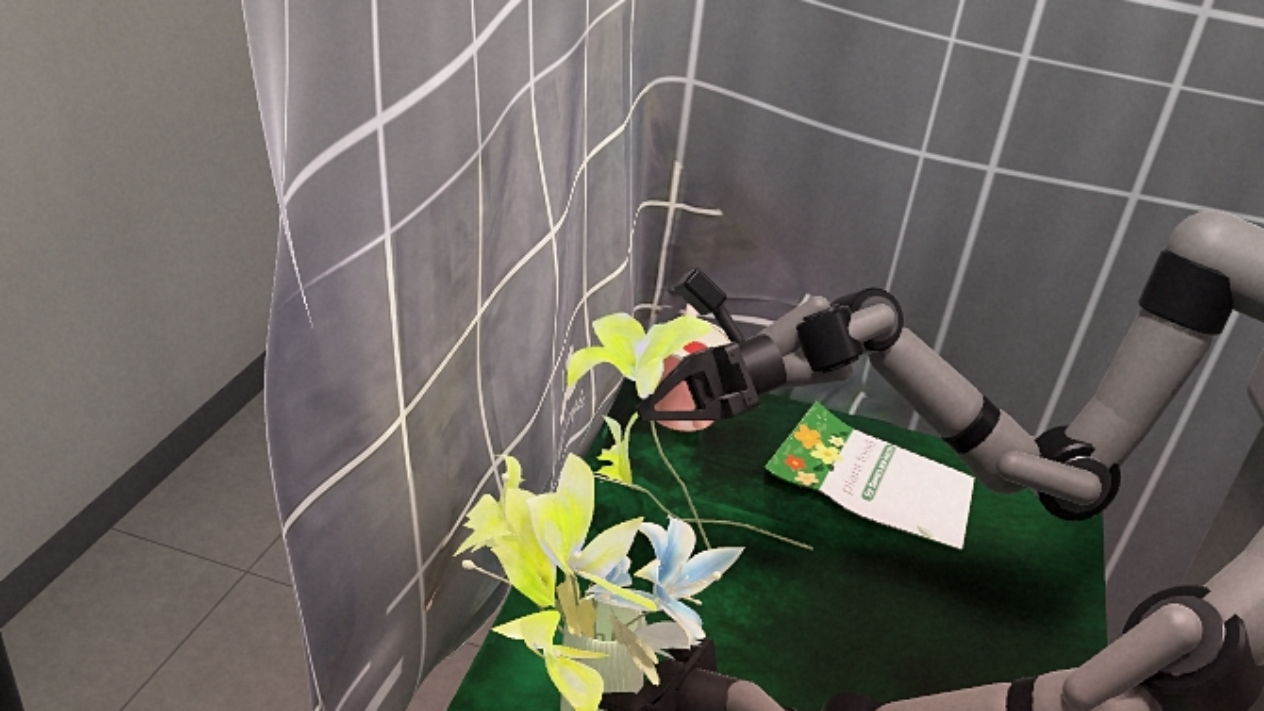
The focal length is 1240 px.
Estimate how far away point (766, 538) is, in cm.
147.9
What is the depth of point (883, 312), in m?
1.21
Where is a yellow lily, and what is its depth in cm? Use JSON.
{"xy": [615, 334], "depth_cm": 116.5}
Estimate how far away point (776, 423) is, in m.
1.67
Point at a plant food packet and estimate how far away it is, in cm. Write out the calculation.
Location: (895, 487)
Edges: (788, 436), (966, 522)
Apparent size = sqrt((966 - 788)^2 + (522 - 436)^2) = 198 px
Actual size: about 25.2 cm
Depth = focal length * actual size / apparent size = 1240 * 25.2 / 198 = 157.8 cm
